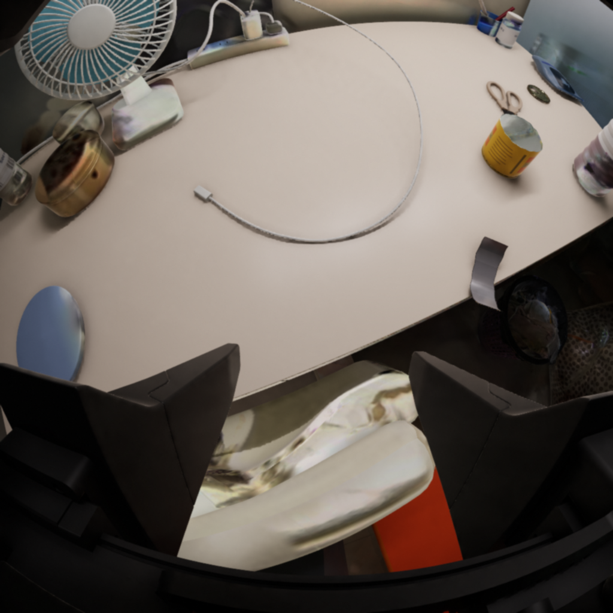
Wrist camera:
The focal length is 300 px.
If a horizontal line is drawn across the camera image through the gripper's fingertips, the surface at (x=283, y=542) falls below it.
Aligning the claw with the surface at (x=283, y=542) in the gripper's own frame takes 3 cm to the left and 22 cm down.
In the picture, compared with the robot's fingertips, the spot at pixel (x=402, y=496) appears lower.
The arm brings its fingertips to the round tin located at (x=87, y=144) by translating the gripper 30 cm to the left, 16 cm up and 24 cm forward.
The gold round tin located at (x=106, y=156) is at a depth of 31 cm.
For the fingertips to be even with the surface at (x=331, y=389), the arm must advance 22 cm.
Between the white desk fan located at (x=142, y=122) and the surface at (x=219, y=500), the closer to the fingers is the surface at (x=219, y=500).
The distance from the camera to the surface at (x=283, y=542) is 22 cm.
